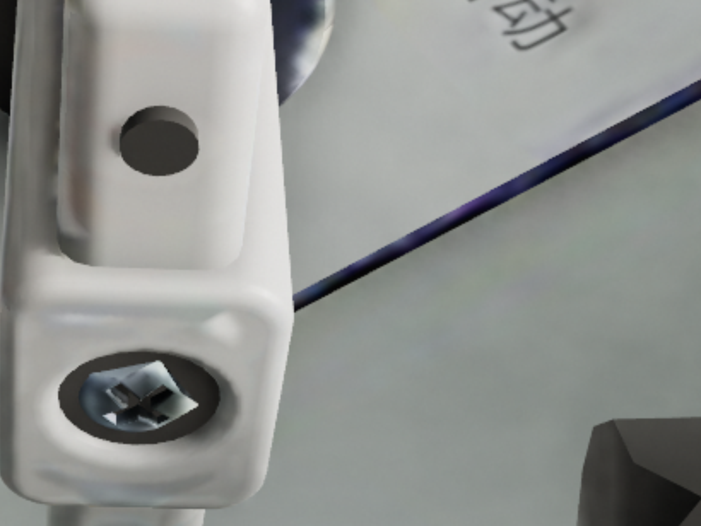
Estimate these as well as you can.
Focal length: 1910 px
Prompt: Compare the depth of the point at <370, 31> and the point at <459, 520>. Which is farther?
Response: the point at <459, 520>

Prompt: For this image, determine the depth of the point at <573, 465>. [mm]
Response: Depth: 127 mm.

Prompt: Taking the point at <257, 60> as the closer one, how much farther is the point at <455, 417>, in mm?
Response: Looks like 61 mm.

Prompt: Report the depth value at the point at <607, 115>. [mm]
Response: Around 94 mm.

